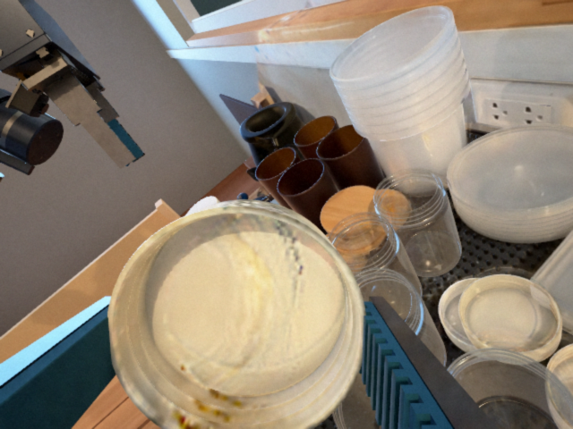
Question: If I'm looking through this camera, how far away is the white lid located at <252, 348>? Tell me briefly.
Answer: About 3.7 inches.

Question: Tell me if the spot at <504, 253> is farther away than the spot at <202, 285>. Answer yes or no.
Answer: Yes.

Question: Which would the camera see as farther away: the spot at <380, 371> or the spot at <242, 382>? Tell me briefly.
Answer: The spot at <242, 382>.

Question: Camera-wise, the spot at <544, 264> or the spot at <261, 259>, which is closer? Tell me briefly.
Answer: Pretty sure it's the spot at <261, 259>.

Question: Camera-to-spot at <347, 90> range? Tell me briefly.
Answer: About 12.2 inches.

